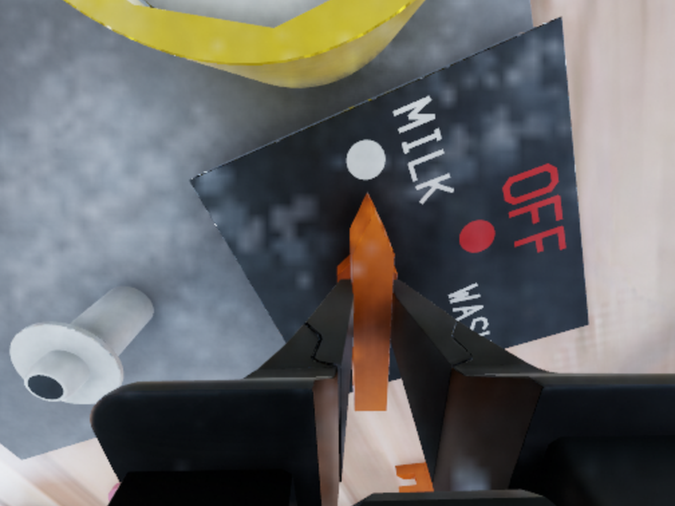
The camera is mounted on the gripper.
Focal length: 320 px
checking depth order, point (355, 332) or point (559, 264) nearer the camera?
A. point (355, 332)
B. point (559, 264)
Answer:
A
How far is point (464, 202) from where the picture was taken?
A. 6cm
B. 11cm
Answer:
B
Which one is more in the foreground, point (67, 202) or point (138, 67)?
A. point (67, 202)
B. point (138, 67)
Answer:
B
